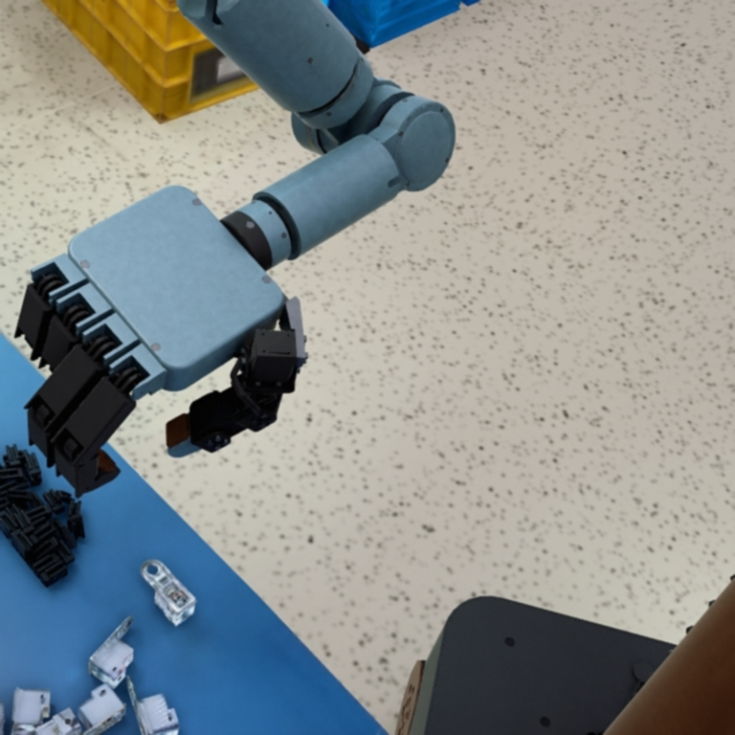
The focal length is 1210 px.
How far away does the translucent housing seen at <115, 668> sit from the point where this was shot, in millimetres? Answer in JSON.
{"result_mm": 803}
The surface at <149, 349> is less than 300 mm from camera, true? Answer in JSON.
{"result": false}
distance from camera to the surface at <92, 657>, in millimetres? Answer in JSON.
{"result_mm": 805}
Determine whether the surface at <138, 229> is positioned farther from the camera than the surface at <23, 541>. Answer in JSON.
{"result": false}
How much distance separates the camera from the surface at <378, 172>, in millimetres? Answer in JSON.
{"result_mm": 778}
